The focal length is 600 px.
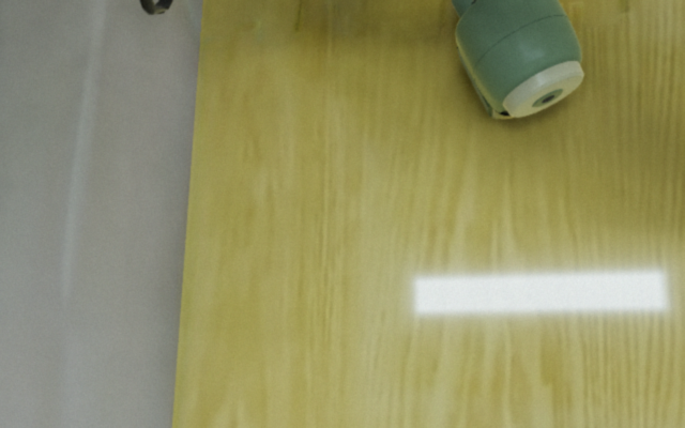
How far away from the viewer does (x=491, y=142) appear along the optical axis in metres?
0.411

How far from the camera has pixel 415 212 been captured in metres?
0.415

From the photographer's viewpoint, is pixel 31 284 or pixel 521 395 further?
pixel 521 395

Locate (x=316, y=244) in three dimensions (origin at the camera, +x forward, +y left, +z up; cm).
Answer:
(42.8, 1.9, -2.2)

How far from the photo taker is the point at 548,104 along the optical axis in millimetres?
373

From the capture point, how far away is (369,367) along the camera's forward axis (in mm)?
407

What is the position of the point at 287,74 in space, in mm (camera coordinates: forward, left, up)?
(453, 42, 106)

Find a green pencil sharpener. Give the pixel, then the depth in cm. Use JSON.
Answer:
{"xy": [519, 70], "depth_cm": 34.0}

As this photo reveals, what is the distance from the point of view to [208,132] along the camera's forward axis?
46.1cm

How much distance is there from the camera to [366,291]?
41.5 cm

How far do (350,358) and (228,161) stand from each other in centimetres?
17.3

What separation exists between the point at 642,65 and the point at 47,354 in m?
0.403

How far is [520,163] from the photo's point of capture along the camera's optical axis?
404 millimetres

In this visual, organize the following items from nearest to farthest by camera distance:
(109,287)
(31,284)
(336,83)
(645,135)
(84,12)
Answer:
1. (31,284)
2. (84,12)
3. (109,287)
4. (645,135)
5. (336,83)

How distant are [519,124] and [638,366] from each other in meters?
0.172

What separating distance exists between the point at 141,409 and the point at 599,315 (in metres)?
0.304

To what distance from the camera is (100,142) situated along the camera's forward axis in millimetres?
355

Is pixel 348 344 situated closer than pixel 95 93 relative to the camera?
No
